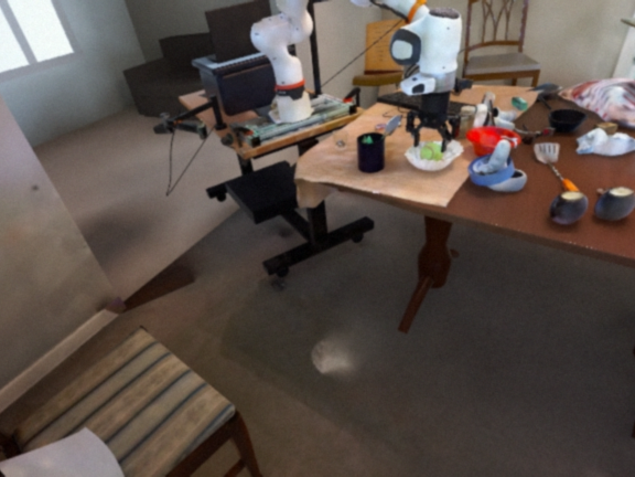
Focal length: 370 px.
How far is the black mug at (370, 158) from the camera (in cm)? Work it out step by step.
Physical span ≈ 12.7 cm
Edge pixels: (370, 132), (370, 173)
Apparent span = 173 − 132 = 41 px
Distance from the camera = focal length × physical span ÷ apparent span = 370 × 12.7 ÷ 41 = 114.6 cm
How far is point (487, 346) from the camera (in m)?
1.466
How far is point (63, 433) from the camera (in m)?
0.950
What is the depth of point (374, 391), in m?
1.390
